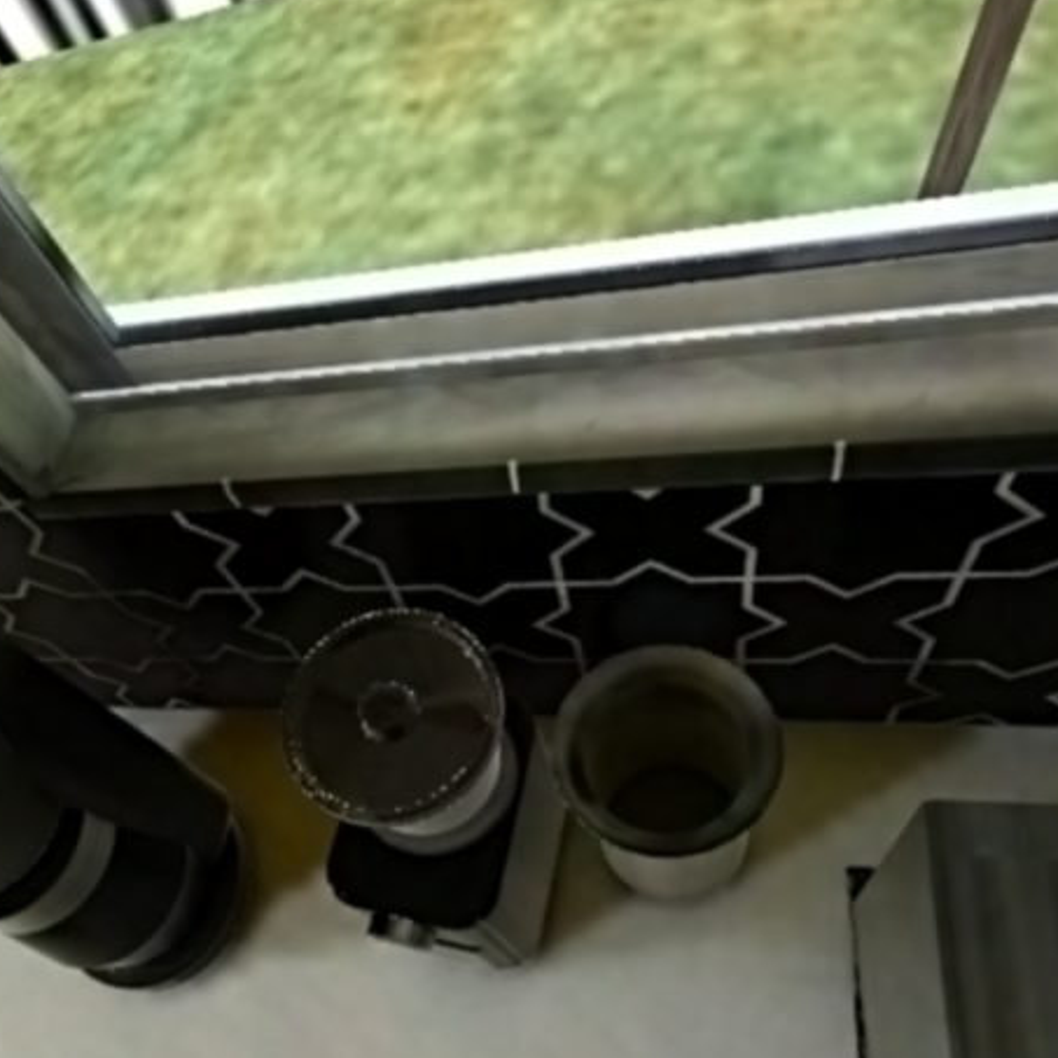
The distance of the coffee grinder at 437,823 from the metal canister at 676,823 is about 25.3 cm.
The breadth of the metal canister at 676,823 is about 12.9 cm.
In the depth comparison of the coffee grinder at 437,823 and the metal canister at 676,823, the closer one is the coffee grinder.
